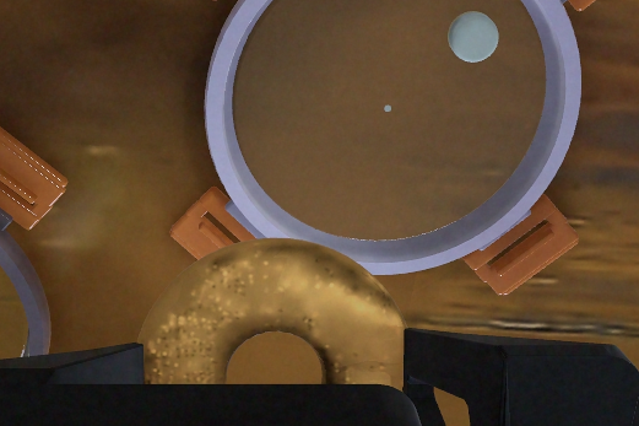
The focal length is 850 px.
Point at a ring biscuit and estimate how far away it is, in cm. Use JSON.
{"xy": [196, 325], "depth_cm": 18.3}
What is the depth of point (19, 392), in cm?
11.5
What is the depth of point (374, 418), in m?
0.108
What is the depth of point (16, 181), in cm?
28.2
